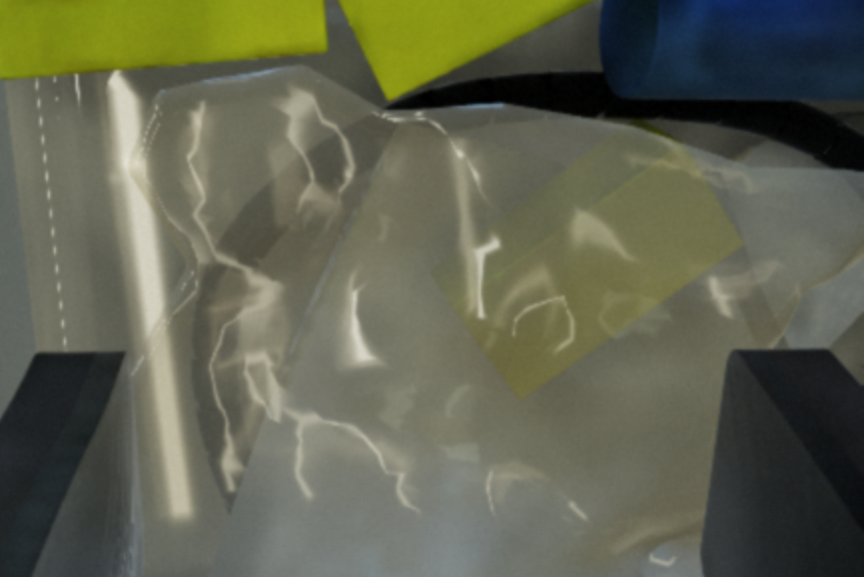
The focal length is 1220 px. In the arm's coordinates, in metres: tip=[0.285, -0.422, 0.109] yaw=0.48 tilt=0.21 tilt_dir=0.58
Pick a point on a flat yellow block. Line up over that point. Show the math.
Flat yellow block: at (188, 36)
Where the gripper would land: (232, 90)
Error right in the picture: about -0.008 m
Error up in the picture: about 0.012 m
Picture right, in the arm's axes = (cos(yaw), sin(yaw)) = (cos(0.48), sin(0.48)) = (0.887, 0.462)
Picture up, in the arm's axes = (-sin(yaw), cos(yaw)) = (-0.462, 0.887)
Move = error right * picture right + error up * picture up = -0.008 * (0.887, 0.462) + 0.012 * (-0.462, 0.887) = (-0.013, 0.007) m
Goal = tip + move = (0.285, -0.422) + (-0.013, 0.007) = (0.272, -0.415) m
Distance to move = sqrt((-0.013)^2 + 0.007^2) = 0.015 m
Lined up before the move (within 0.02 m)? 0.015 < 0.02, so yes
